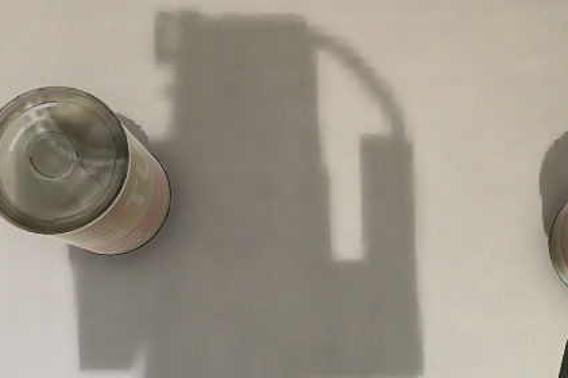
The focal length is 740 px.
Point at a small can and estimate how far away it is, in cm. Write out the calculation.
Position in the image: (96, 201)
Opposite edges: (54, 238), (101, 101)
Size in pixels = √((101 − 54)² + (238 − 101)²) = 145 px
Actual size ≈ 5.2 cm
Depth = focal length × actual size / size in pixels = 740 × 5.2 / 145 = 26.5 cm
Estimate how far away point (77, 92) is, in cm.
26.6
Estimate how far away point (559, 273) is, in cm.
33.4
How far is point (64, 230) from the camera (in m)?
0.26
